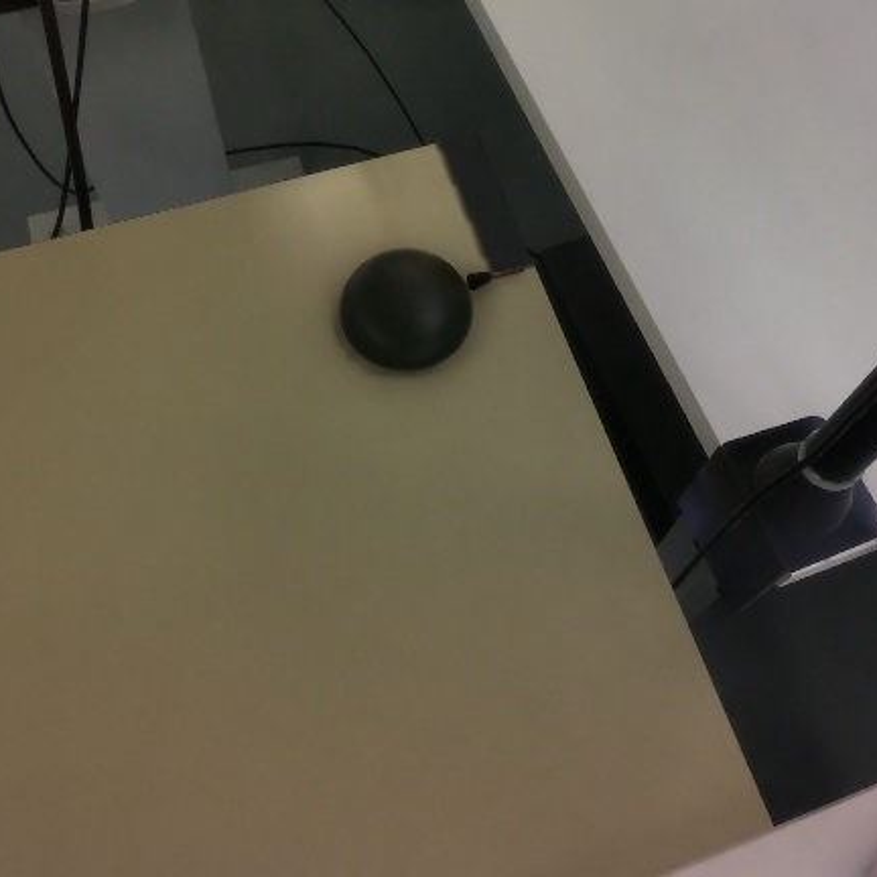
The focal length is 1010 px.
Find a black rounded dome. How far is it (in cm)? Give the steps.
Pixel: (396, 321)
Edges: (416, 371), (436, 254)
Apparent size = √((436 − 416)² + (371 − 254)²) = 119 px
True size ≈ 8.0 cm
Distance = focal length × true size ÷ apparent size = 1010 × 8.0 ÷ 119 = 67.9 cm
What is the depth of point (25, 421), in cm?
63.2
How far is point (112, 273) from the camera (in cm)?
67.6
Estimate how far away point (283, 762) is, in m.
0.55
